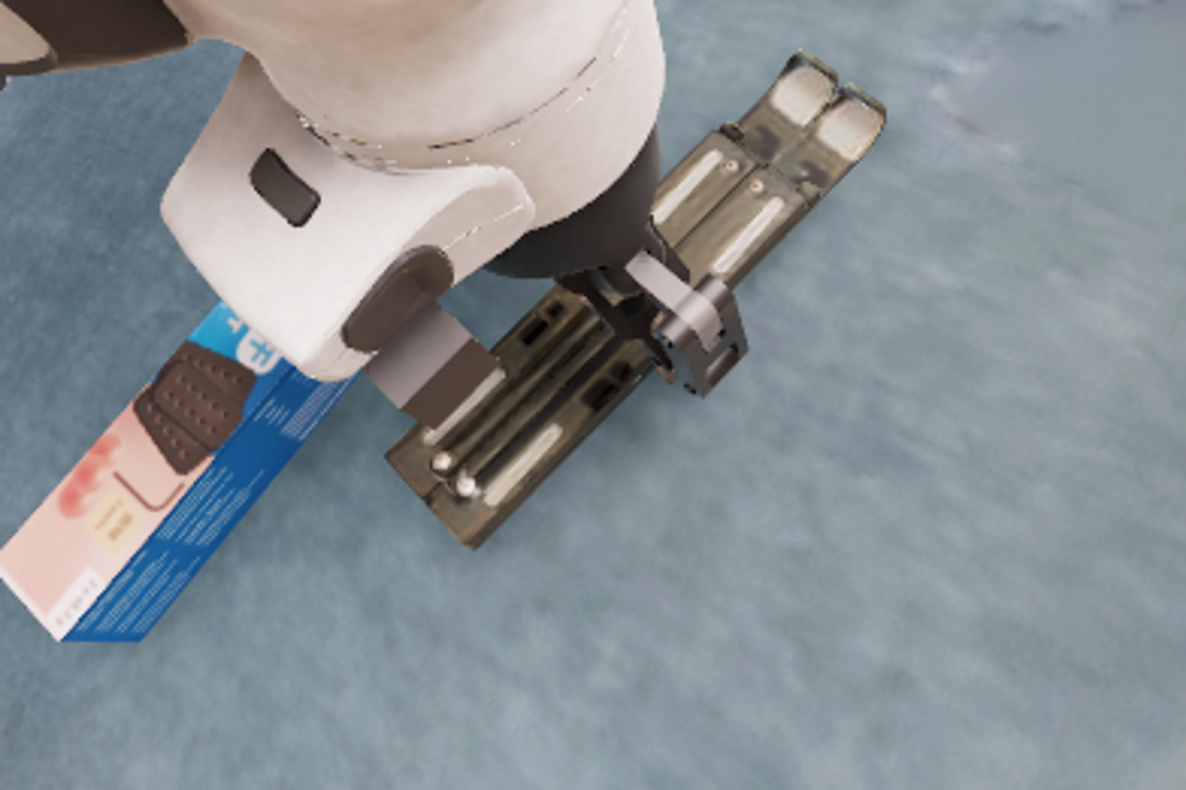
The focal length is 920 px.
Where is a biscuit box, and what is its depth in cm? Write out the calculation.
Pixel: (228, 422)
Opposite edges: (112, 424), (235, 526)
Apparent size = √((235 − 112)² + (526 − 424)²) = 160 px
Physical size ≈ 6.8 cm
Distance from the camera = focal length × physical size / apparent size = 920 × 6.8 / 160 = 39.1 cm
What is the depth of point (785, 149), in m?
0.420
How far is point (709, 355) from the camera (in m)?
0.303
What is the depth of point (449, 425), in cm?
39.5
